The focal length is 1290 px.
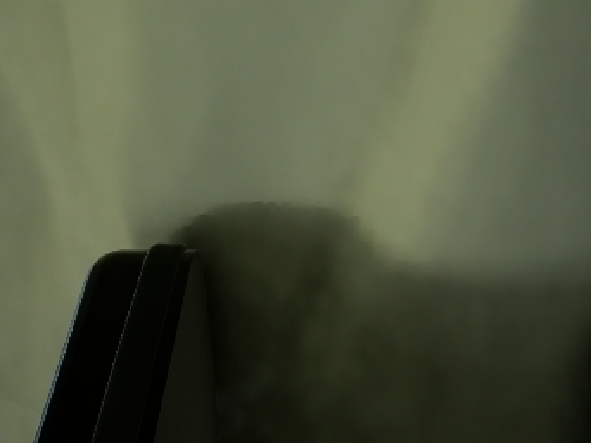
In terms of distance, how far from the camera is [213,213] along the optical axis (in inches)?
3.08

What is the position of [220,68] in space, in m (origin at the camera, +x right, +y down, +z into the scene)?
(-0.004, -0.009, 0.074)

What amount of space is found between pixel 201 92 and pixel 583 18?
24mm

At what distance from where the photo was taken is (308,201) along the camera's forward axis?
7.6 cm

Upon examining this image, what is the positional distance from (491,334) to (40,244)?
0.198 feet

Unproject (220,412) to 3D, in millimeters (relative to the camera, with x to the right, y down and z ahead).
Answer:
(-5, 13, 86)

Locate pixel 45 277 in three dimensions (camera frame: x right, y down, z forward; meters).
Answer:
(-0.023, 0.005, 0.119)

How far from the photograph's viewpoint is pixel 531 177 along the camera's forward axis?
0.210 feet

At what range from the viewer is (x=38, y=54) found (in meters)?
0.099

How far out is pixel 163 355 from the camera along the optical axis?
0.068m

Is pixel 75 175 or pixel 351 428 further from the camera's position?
pixel 75 175

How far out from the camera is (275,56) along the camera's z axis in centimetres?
7.2

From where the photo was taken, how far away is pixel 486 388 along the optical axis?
0.071 metres

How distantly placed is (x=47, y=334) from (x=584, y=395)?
2.46 inches

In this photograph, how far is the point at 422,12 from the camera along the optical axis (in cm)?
6.7

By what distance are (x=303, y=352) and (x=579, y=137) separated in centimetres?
2.4

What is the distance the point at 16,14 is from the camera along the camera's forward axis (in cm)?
10.0

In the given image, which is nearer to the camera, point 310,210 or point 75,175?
point 310,210
